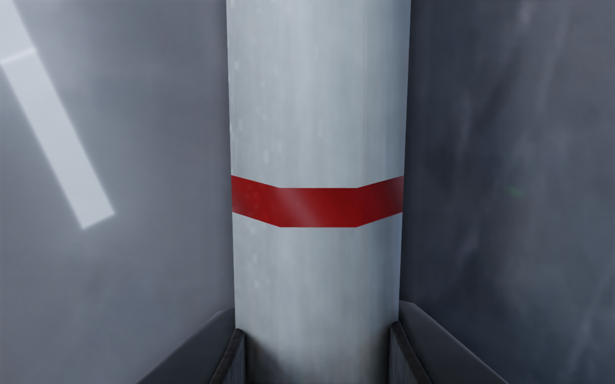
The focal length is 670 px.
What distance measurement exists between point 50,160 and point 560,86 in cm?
7.5

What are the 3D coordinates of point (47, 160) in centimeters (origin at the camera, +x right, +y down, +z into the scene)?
(-3.8, -0.5, 9.9)

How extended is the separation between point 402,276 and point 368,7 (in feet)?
0.173

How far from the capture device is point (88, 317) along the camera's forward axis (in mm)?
106

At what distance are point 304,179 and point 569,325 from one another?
2.45 inches

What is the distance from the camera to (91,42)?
0.095m

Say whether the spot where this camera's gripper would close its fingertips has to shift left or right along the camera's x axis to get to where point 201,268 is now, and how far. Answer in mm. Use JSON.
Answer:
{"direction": "left", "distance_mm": 17}

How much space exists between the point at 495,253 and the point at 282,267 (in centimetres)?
4.7

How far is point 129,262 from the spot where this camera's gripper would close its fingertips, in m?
0.034

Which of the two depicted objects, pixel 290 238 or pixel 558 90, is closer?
pixel 290 238

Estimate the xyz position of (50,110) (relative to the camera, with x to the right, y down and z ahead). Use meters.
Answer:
(-0.037, -0.012, 0.097)

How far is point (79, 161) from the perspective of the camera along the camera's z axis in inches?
3.91

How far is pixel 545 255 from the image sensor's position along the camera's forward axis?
0.103 metres

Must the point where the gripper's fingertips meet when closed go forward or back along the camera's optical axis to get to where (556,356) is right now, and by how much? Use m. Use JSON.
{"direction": "forward", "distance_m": 0.020}

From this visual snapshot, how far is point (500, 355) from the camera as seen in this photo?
107 millimetres

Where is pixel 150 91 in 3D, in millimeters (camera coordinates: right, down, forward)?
(-23, -14, 97)

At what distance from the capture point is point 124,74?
0.315 feet

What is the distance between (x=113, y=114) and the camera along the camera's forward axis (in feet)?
0.320

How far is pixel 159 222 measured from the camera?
10.2 cm

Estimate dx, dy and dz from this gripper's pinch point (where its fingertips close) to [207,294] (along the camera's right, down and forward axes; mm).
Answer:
(-17, -4, 17)

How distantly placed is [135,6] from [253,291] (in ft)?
0.153

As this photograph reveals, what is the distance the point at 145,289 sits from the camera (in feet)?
0.343

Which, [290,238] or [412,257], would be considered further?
[412,257]

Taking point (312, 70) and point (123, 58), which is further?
point (123, 58)
